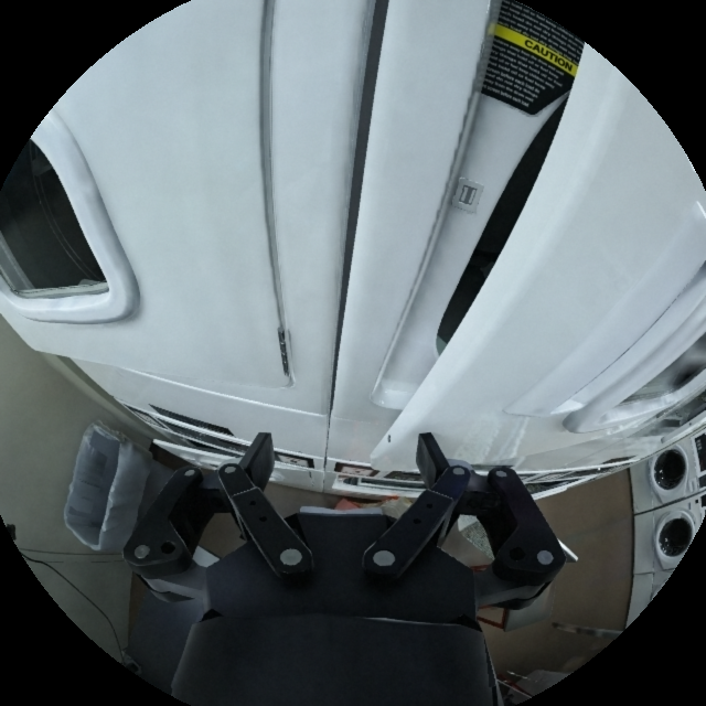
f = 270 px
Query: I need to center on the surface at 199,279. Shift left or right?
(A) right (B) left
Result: B
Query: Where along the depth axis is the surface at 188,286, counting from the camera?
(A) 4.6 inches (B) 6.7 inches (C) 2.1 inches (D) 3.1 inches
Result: B
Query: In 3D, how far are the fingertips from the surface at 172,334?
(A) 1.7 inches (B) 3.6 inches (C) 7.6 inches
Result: C
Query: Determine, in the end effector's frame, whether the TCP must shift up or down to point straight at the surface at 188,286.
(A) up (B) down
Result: A
